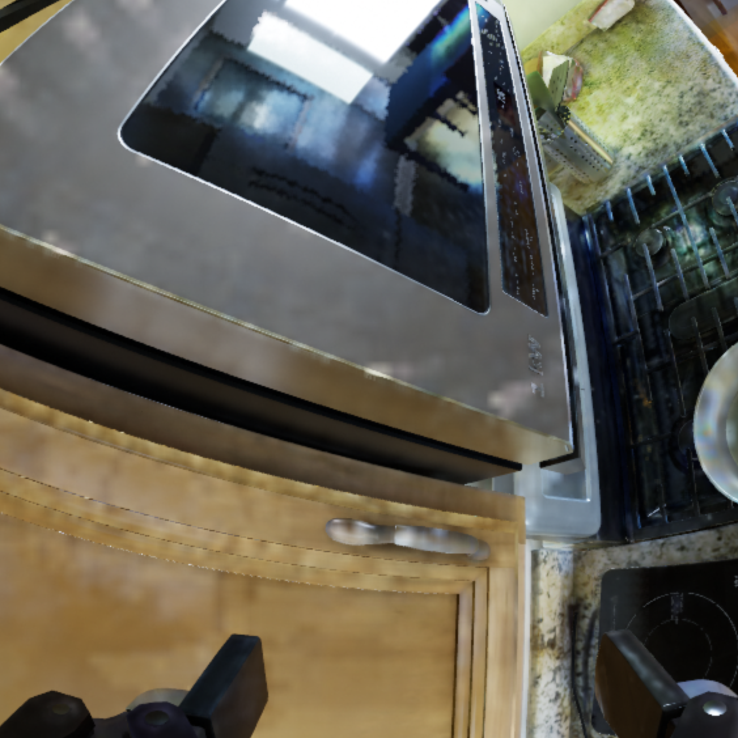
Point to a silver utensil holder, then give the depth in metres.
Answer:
(592,174), 1.035 metres

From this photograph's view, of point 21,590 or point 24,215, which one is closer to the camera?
point 24,215

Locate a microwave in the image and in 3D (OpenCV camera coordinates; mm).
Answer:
(217,143), at (-76, -108, 214)

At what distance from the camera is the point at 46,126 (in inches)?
6.48

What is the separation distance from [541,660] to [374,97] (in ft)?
2.770

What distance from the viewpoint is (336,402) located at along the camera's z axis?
10.05 inches

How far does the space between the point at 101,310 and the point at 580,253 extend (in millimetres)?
1017

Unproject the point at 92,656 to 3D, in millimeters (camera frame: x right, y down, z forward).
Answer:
(-136, 138, 183)

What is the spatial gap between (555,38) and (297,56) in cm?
149.5

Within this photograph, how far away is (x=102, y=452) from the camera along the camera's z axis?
0.213 metres

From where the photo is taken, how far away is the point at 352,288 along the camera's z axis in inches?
9.07

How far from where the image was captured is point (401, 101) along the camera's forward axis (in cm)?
31.4

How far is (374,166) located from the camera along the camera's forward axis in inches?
10.70

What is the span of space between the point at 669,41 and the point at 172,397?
142.5 cm

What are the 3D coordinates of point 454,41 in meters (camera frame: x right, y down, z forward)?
(0.080, -0.333, 0.416)

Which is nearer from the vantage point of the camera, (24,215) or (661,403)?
(24,215)

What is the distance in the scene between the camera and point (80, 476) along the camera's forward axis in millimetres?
203

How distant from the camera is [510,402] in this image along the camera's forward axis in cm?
26.9

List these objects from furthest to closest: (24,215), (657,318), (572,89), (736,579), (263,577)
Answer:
(572,89), (657,318), (736,579), (263,577), (24,215)
